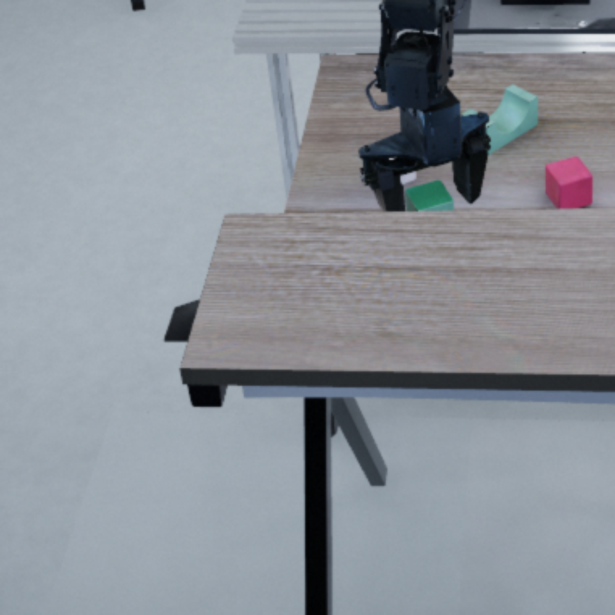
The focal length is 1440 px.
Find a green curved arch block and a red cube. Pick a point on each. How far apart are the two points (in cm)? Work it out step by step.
Green curved arch block: pixel (506, 121), depth ≈ 123.1 cm
Red cube: pixel (568, 184), depth ≈ 113.0 cm
Offset across the image ≈ 7.0 cm
Depth offset = 123.1 − 113.0 = 10.1 cm
Total distance = √(offset across the image² + depth offset²) = √(7.0² + 10.1²) = 12.3 cm
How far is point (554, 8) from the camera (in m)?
1.39
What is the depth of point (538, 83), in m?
1.30
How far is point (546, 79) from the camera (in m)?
1.30
